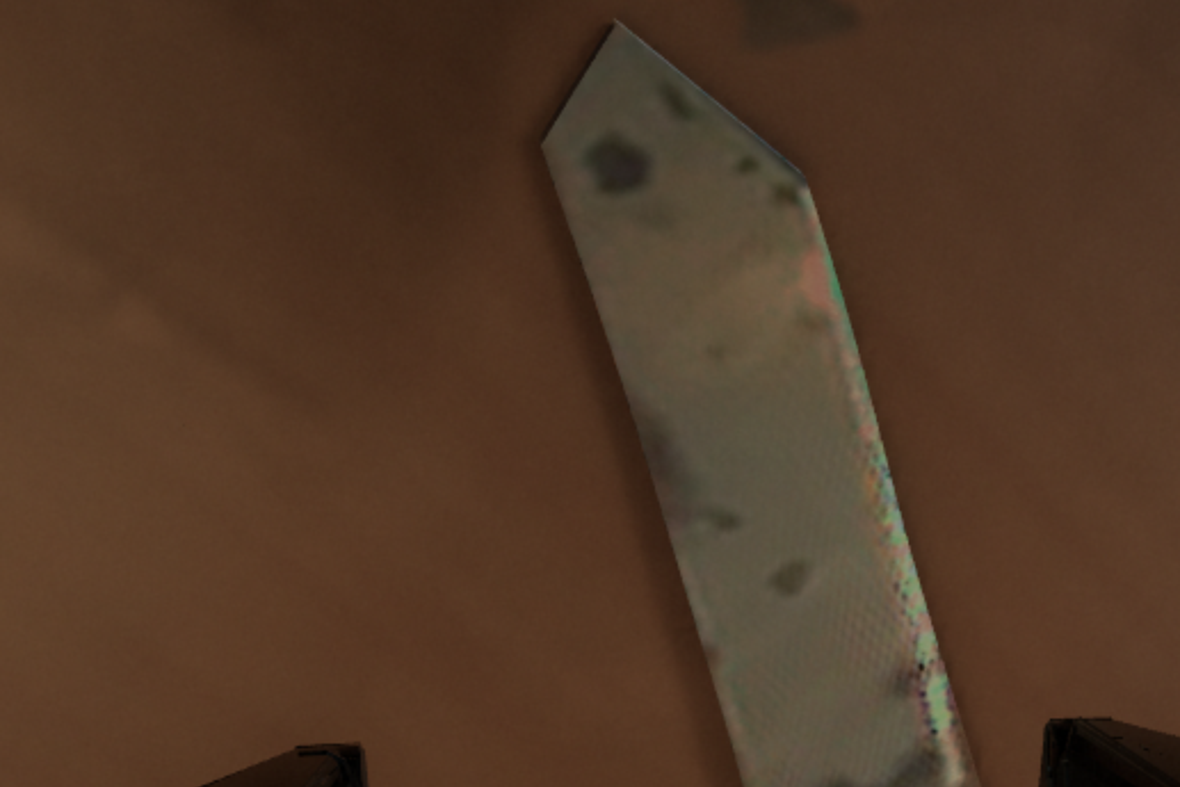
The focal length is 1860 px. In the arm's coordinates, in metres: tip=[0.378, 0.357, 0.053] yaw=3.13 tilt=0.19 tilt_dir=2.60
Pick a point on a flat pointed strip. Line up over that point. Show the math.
Flat pointed strip: at (797, 509)
Going straight down, the gripper lands at: (574, 404)
Offset right in the image ≈ 0.017 m
Offset up in the image ≈ -0.011 m
Image right, in the arm's axes = (cos(yaw), sin(yaw)) = (cos(3.13), sin(3.13)) = (-1.000, 0.012)
Image up, in the arm's axes = (-sin(yaw), cos(yaw)) = (-0.012, -1.000)
Move = offset right × image right + offset up × image up = 0.017 × (-1.000, 0.012) + (-0.011) × (-0.012, -1.000) = (-0.017, 0.011) m
Target = tip + move = (0.378, 0.357) + (-0.017, 0.011) = (0.361, 0.368) m
Distance to move = √((-0.017)² + 0.011²) = 0.02025 m
Lined up before the move (within 0.02 m)? 0.02025 ≥ 0.02, so no
